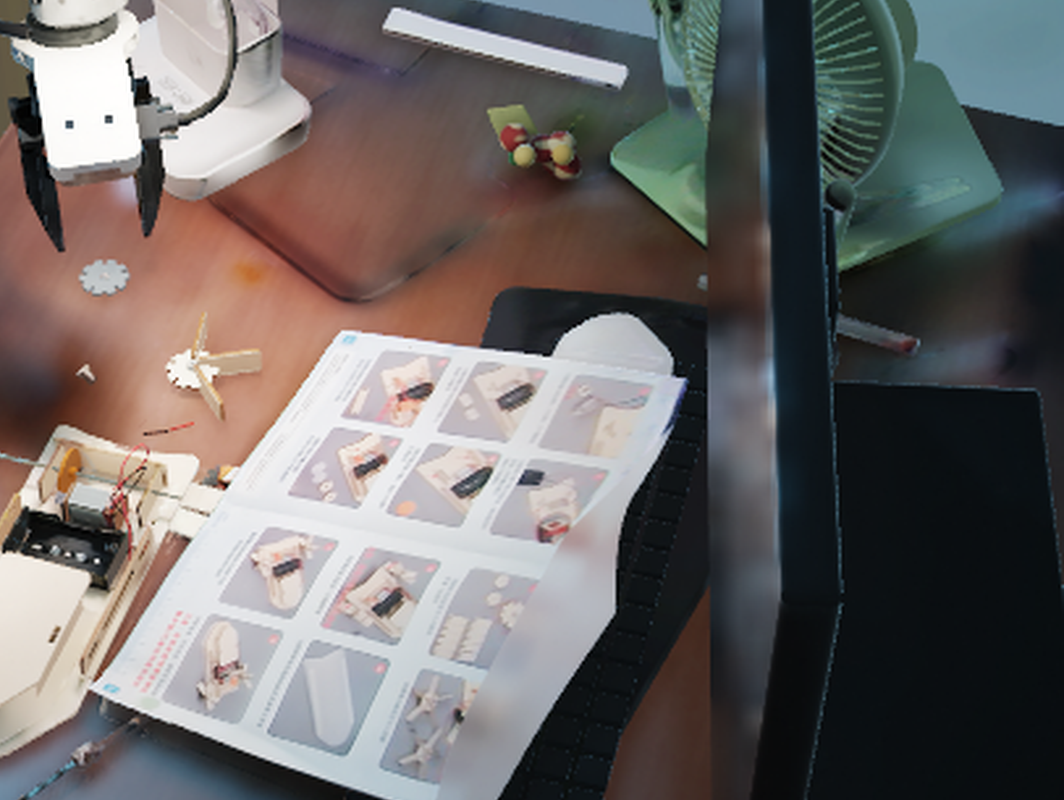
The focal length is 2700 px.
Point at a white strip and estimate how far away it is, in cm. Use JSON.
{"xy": [494, 48], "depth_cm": 167.8}
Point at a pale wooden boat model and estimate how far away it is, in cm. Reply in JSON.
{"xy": [38, 625], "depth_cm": 133.7}
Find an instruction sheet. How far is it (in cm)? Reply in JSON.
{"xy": [457, 478], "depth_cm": 139.1}
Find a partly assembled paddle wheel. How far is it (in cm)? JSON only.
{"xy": [190, 363], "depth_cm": 148.0}
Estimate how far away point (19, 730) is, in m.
1.32
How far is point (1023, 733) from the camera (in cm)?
127.7
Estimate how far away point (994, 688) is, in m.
1.29
